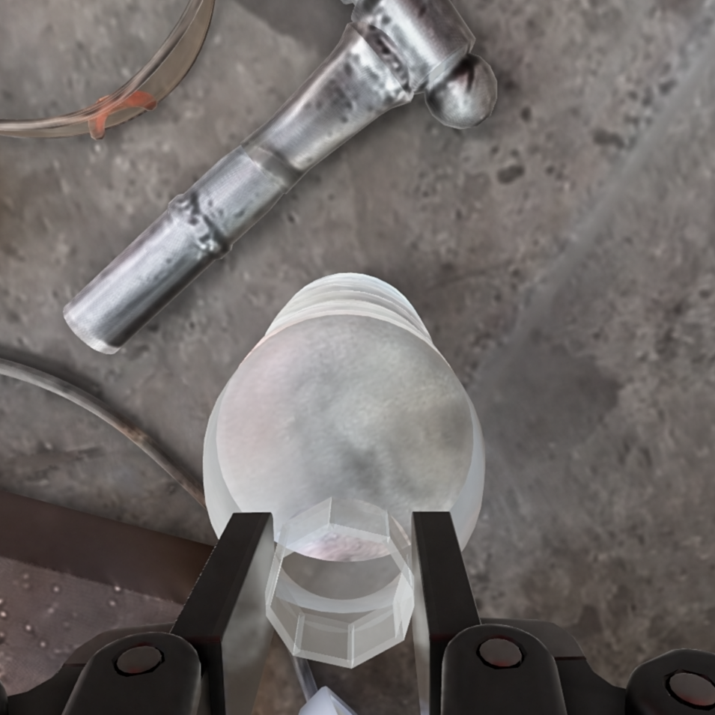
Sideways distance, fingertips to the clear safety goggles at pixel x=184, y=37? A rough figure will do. Left: 3 inches
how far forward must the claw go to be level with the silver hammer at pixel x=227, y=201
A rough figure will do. 7 inches
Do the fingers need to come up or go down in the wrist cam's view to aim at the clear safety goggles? Up
